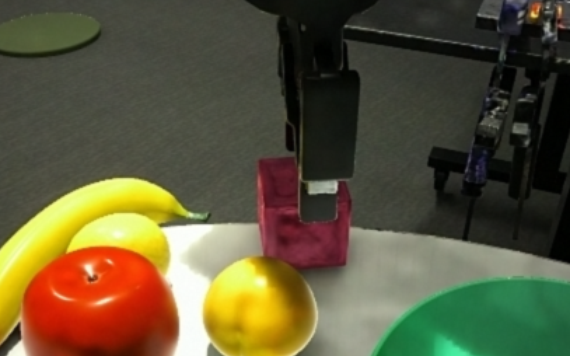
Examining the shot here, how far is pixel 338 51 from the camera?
321 millimetres

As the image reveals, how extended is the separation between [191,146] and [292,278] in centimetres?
170.6

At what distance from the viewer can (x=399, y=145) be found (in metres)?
2.022

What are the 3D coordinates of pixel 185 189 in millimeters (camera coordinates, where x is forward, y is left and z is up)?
(1809, 278, -33)

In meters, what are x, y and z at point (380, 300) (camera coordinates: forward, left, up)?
(0.393, -0.058, -0.075)

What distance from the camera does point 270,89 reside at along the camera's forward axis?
2.356 metres

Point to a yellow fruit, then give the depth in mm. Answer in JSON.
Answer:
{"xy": [244, 297], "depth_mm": 325}

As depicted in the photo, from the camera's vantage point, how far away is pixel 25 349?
30.2 cm

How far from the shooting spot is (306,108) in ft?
0.989

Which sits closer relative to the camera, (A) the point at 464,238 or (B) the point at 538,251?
(A) the point at 464,238

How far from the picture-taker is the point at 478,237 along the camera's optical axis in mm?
1632

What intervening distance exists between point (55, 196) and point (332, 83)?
162.1 centimetres

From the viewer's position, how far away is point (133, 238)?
1.193ft

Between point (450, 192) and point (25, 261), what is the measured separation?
1.554 m

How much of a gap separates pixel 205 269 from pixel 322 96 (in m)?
0.168

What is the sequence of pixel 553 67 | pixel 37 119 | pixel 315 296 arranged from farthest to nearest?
1. pixel 37 119
2. pixel 553 67
3. pixel 315 296

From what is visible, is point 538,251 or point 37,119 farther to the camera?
point 37,119

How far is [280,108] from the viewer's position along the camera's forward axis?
2.226 meters

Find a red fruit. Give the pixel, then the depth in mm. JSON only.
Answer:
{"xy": [88, 321], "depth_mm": 286}
